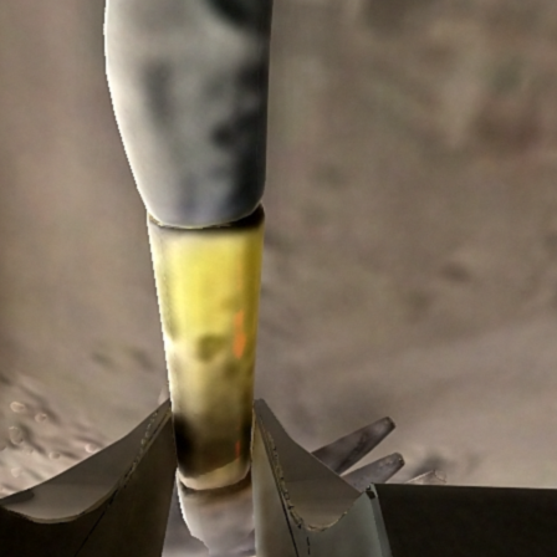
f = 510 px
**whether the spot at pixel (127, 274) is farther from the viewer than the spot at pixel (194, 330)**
Yes.

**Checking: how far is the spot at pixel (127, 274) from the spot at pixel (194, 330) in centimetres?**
3.9

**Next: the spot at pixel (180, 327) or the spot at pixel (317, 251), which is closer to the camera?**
spot at pixel (180, 327)

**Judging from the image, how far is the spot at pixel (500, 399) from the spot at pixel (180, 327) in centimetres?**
11.4

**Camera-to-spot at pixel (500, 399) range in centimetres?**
16.7

